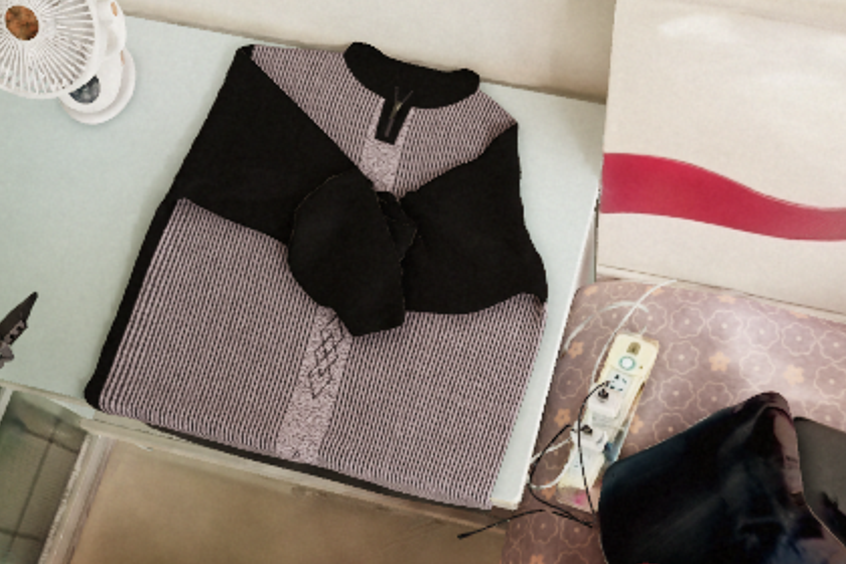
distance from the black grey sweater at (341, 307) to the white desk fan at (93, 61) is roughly 0.384 m
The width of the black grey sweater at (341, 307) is 0.487 m.
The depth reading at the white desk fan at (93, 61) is 1.113 m.
